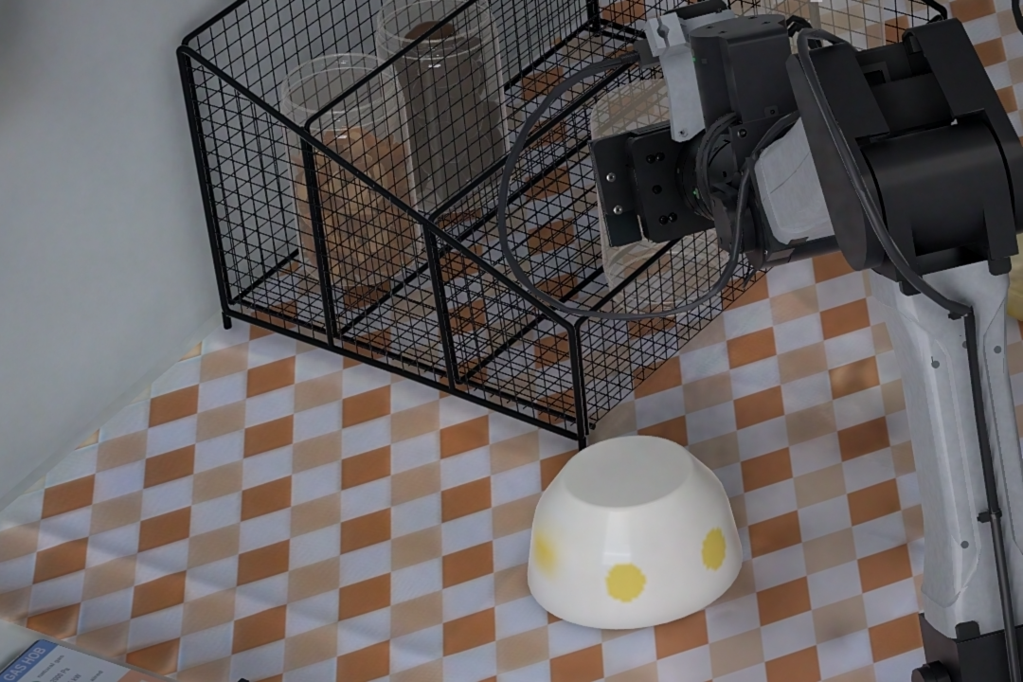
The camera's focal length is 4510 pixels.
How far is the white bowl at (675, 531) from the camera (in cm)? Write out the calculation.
Physical span ≈ 12.1 cm
Edge pixels: (531, 532), (737, 532)
Span in the image = 737 − 531 = 206 px
Distance from the camera = focal length × physical span ÷ span in the image = 4510 × 12.1 ÷ 206 = 264.9 cm
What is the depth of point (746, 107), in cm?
256.7
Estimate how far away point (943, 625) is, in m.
2.335
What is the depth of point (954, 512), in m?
2.314
